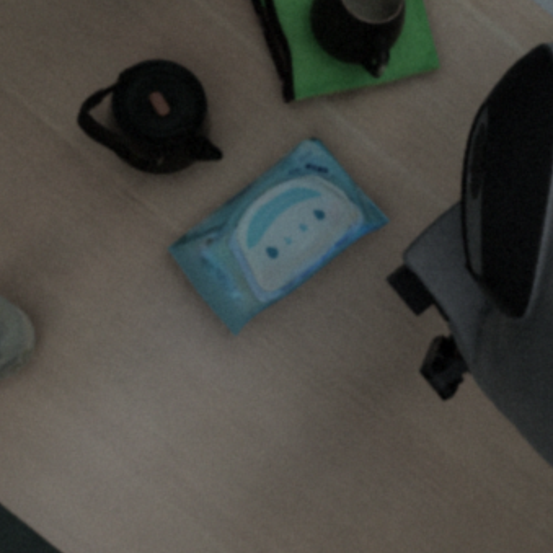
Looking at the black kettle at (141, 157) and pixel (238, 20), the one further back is pixel (238, 20).
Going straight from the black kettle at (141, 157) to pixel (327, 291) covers 8.5 inches.
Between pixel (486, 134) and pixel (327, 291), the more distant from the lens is pixel (327, 291).
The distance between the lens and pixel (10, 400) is 24.9 inches.
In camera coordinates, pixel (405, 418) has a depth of 27.0 inches.
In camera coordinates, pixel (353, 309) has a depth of 27.3 inches.
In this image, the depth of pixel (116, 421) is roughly 25.4 inches.
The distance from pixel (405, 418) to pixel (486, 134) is 17.3 inches.
